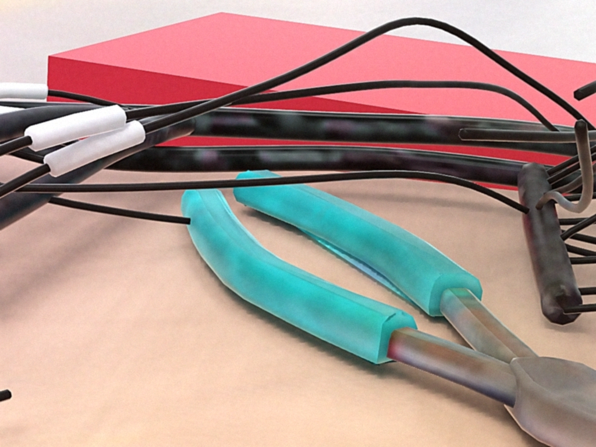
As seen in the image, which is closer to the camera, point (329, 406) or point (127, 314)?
point (329, 406)

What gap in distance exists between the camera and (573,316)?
374mm

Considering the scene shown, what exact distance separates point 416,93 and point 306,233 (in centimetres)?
31.0

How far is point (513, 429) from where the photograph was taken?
313mm

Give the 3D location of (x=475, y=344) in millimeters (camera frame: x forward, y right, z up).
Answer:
(344, 44, -30)

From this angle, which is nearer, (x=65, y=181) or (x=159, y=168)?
(x=65, y=181)

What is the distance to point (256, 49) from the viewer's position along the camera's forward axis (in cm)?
83.3

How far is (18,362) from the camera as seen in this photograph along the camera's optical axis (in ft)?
1.075

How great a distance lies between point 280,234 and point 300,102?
0.926 feet

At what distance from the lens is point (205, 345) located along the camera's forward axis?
0.347 m

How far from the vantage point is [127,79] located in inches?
29.65

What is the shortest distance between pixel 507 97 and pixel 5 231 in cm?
38.9

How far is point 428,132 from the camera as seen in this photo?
0.492 m

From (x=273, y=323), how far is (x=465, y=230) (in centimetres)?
12.0

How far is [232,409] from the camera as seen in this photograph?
1.022 feet

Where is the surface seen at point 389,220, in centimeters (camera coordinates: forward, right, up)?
(46.9, 3.1, 0.1)
